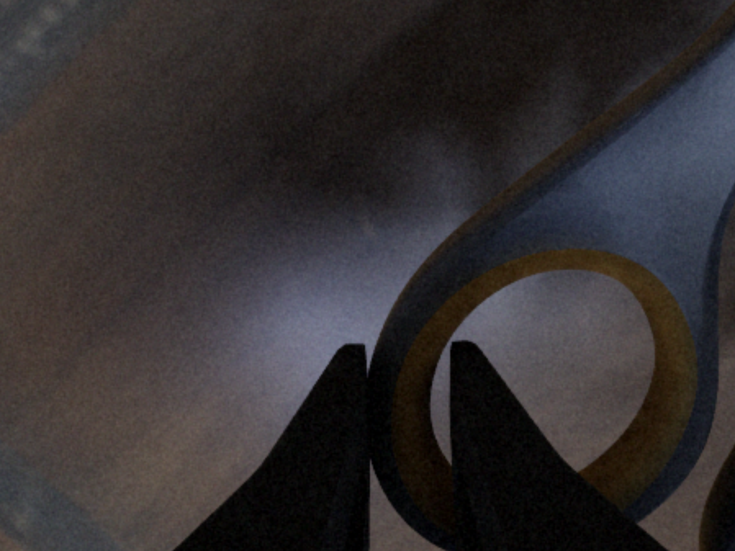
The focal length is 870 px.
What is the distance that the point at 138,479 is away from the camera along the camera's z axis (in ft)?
0.616

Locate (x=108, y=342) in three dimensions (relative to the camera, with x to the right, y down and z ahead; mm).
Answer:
(-51, 13, 175)

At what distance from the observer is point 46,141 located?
0.159 meters

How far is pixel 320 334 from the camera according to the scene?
17.0cm

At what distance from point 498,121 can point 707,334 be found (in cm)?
6.5

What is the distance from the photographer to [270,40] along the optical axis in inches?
5.83

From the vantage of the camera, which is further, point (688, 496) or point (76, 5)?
point (688, 496)

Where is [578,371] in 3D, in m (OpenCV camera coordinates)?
(0.041, 0.019, 0.168)

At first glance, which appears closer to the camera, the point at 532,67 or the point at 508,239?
the point at 508,239

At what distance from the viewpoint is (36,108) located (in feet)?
0.516

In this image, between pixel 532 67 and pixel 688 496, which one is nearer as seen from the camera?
pixel 532 67

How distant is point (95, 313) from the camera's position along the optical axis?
173 millimetres

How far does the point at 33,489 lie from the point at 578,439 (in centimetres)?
11.6

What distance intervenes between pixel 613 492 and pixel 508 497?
42mm

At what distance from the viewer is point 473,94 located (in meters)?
0.148

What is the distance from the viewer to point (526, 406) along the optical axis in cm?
17.2

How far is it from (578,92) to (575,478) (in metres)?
0.089
